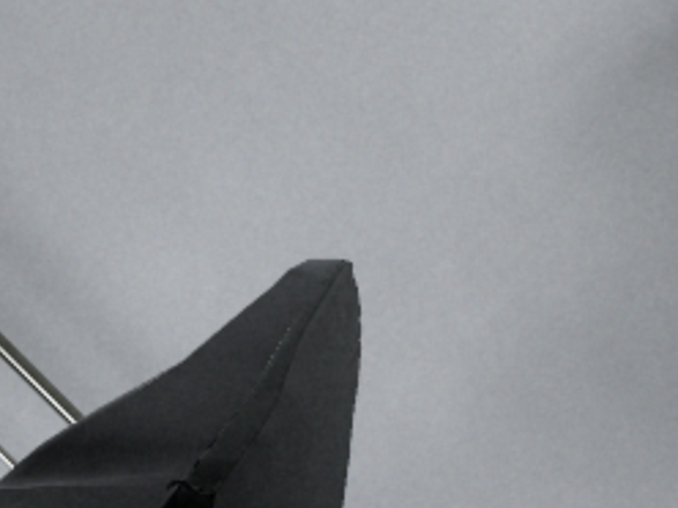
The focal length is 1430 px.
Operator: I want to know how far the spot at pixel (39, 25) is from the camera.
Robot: Along the camera's viewing axis, the spot at pixel (39, 25) is 310 mm out.
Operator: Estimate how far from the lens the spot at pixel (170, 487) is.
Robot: The spot at pixel (170, 487) lies at roughly 89 mm from the camera.
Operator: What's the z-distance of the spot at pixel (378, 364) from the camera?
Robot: In this image, the depth of the spot at pixel (378, 364) is roughly 306 mm.
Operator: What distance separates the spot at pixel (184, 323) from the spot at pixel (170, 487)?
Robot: The Euclidean distance from the spot at pixel (184, 323) to the spot at pixel (170, 487) measures 244 mm.
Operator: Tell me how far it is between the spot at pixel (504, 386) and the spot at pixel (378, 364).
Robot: The Euclidean distance from the spot at pixel (504, 386) to the spot at pixel (378, 364) measures 30 mm.
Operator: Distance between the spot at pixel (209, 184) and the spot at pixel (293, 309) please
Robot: distance from the spot at pixel (209, 184) to the spot at pixel (293, 309) is roughly 179 mm
